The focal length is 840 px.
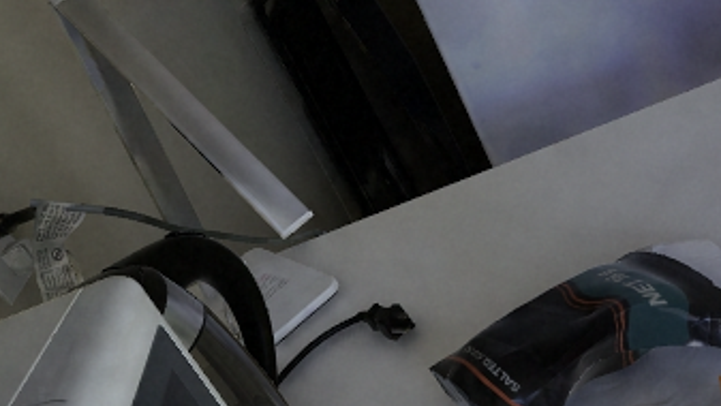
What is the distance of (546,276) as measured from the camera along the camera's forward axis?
0.73m

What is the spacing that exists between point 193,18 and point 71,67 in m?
0.52

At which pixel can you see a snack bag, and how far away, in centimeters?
[589, 342], 52.6 centimeters

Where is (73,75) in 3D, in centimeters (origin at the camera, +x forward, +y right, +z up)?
(110.3, -38.6, 17.1)

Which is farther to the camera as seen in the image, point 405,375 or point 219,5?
point 219,5

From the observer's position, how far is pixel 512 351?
545mm

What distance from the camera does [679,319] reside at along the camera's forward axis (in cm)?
53.9

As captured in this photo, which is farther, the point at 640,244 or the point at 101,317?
the point at 640,244

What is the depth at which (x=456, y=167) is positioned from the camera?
2153 millimetres

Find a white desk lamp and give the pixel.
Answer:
[105,67]

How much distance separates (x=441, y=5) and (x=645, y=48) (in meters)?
0.35

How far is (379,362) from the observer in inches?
28.74

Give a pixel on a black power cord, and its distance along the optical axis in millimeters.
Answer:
(377, 315), 757 millimeters

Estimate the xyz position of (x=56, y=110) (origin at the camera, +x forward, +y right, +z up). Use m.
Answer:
(1.033, -0.384, 0.118)

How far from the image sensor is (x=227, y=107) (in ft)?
5.20

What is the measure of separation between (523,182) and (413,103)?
1.25 m

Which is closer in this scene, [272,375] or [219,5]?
[272,375]

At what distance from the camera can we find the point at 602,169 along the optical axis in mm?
829

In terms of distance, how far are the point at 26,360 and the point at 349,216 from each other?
1763 mm

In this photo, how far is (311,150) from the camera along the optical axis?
6.509 feet
